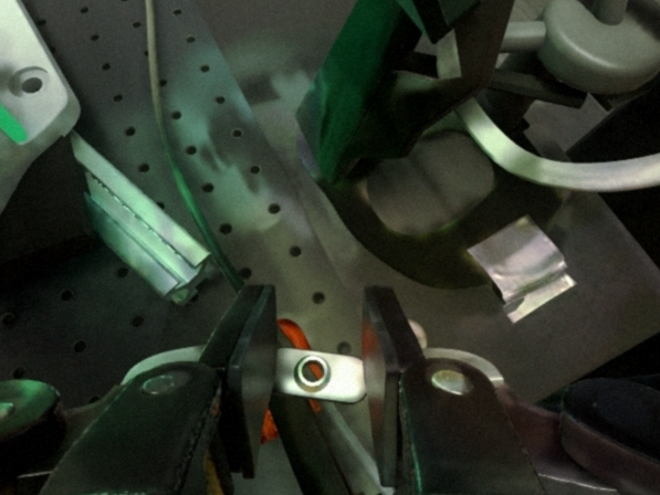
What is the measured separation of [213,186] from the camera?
20.8 cm

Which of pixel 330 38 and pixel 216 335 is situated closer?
pixel 216 335

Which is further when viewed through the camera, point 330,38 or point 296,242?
point 330,38

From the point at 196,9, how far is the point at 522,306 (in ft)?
0.833

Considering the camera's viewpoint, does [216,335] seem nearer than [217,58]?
Yes

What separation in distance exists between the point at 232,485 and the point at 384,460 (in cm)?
2.3

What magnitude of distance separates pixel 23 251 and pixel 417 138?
0.523 ft

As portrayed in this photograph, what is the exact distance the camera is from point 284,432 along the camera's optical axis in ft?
0.479

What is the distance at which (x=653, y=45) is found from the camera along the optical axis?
13.8 centimetres

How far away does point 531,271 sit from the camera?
198 mm

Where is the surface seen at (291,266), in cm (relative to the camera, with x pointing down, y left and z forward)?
(0.9, 1.8, 19.2)

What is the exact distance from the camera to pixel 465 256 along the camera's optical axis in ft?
0.667

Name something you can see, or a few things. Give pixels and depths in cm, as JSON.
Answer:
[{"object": "slot nut", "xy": [290, 364], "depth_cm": 9.9}]

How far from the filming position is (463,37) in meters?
0.135

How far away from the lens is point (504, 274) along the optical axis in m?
0.198

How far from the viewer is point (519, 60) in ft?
0.576

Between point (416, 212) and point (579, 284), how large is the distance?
8.7cm

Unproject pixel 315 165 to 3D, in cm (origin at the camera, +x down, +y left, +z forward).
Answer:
(-4.4, 0.8, 22.2)
